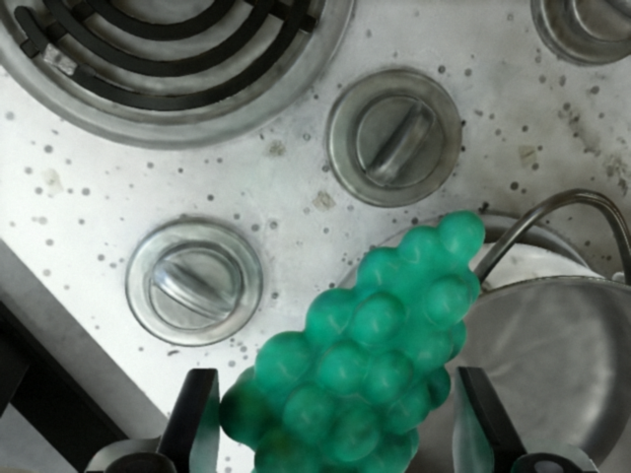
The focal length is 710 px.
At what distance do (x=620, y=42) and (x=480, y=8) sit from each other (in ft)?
0.188

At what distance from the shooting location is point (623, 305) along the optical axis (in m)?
0.268

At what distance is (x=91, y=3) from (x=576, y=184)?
19.7 cm

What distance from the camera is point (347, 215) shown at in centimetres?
28.3

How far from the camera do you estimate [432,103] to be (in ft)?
0.886

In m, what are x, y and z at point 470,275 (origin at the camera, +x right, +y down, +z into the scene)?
(0.034, 0.008, 0.155)

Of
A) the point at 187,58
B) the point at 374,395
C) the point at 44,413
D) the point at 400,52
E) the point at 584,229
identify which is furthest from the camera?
the point at 44,413

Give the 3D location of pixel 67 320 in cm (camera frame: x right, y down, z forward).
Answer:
(-30.2, 10.3, 87.1)

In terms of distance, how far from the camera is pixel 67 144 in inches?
10.26

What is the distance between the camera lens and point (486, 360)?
288 mm

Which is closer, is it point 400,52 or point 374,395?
point 374,395

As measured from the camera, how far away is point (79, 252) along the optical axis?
10.75 inches

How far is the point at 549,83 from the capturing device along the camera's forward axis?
278 mm

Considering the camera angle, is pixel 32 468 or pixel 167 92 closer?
pixel 167 92

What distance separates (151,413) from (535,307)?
0.733m

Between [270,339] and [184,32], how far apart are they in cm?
12.5

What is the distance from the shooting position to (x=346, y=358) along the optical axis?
0.146m
